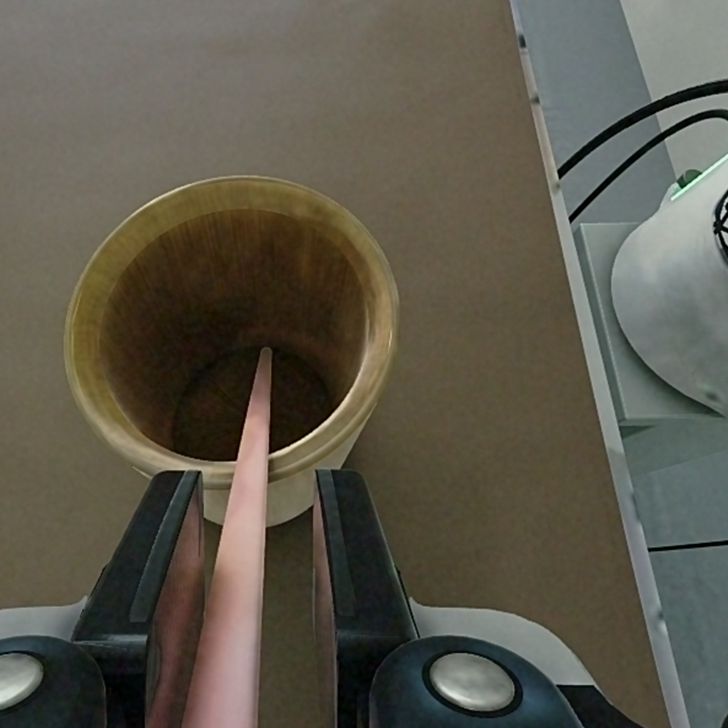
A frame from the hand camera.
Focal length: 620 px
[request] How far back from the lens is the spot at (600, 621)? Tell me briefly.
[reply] The range from the camera to the spot at (600, 621) is 26.6 cm.
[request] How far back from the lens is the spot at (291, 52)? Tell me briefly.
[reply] The range from the camera to the spot at (291, 52) is 34.0 cm.
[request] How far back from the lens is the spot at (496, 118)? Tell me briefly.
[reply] The range from the camera to the spot at (496, 118) is 34.2 cm.
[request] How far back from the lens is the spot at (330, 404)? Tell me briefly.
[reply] The range from the camera to the spot at (330, 404) is 25.9 cm.
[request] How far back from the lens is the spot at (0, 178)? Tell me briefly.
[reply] The range from the camera to the spot at (0, 178) is 29.3 cm.
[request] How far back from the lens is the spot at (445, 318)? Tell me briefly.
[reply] The range from the camera to the spot at (445, 318) is 29.9 cm.
